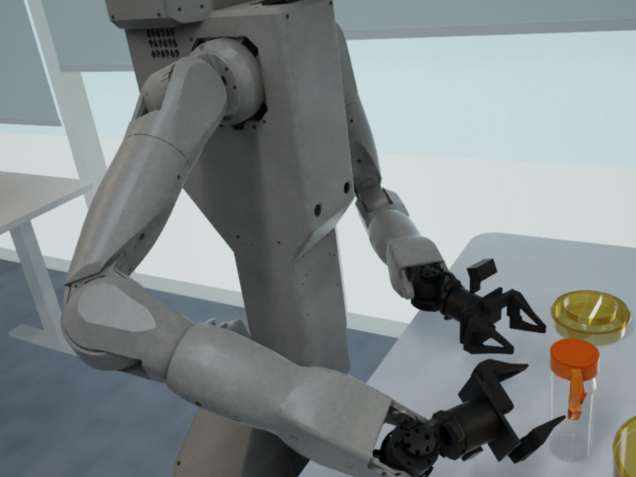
Which object has the greater depth, the spot at pixel (325, 249) or the yellow jug lid at (602, 319)?
=> The spot at pixel (325, 249).
Give me the range from the camera to the orange cup lid at (577, 355).
=> 95.6 centimeters.
how far away is the spot at pixel (255, 461) from the camera in this shot
=> 164.2 centimeters.
What depth does the camera see the spot at pixel (421, 447) at?
=> 78.9 centimeters.
